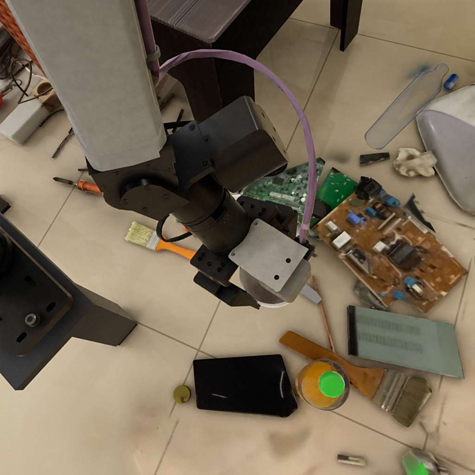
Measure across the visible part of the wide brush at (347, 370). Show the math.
Real span ≈ 21.0 cm
Opposite edges: (279, 339), (397, 393)
Span in pixels = √((397 − 279)² + (393 − 339)²) = 130 px
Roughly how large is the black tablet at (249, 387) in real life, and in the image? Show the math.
Real span ≈ 16.5 cm
Opposite edges: (195, 391), (291, 385)
Span in pixels = √((291 − 195)² + (391 − 385)²) = 96 px
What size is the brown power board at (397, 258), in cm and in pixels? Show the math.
Real span ≈ 24.1 cm
Opposite edges: (343, 201), (438, 301)
Span in pixels = √((438 − 343)² + (301 − 201)²) = 138 px
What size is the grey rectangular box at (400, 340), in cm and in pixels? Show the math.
Real span ≈ 18.3 cm
Opposite edges: (347, 331), (459, 351)
Span in pixels = √((459 − 347)² + (351 − 331)²) = 114 px
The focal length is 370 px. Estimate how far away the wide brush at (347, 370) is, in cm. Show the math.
Distance = focal length × real span / span in pixels = 370 × 21.0 / 130 = 59.8 cm
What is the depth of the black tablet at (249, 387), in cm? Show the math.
Distance = focal length × real span / span in pixels = 370 × 16.5 / 96 = 63.6 cm
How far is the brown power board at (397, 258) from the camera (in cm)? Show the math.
Distance = focal length × real span / span in pixels = 370 × 24.1 / 138 = 64.6 cm
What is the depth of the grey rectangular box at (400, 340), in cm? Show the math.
Distance = focal length × real span / span in pixels = 370 × 18.3 / 114 = 59.4 cm
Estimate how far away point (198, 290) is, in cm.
71.8
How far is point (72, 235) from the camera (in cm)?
78.1
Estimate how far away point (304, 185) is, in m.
0.727
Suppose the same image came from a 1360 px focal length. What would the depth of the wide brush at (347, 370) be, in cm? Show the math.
Distance = focal length × real span / span in pixels = 1360 × 21.0 / 130 = 219.7 cm
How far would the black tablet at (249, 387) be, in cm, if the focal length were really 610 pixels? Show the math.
Distance = focal length × real span / span in pixels = 610 × 16.5 / 96 = 104.8 cm
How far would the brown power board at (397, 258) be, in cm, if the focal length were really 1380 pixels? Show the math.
Distance = focal length × real span / span in pixels = 1380 × 24.1 / 138 = 241.0 cm
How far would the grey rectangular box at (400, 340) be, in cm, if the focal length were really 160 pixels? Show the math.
Distance = focal length × real span / span in pixels = 160 × 18.3 / 114 = 25.7 cm
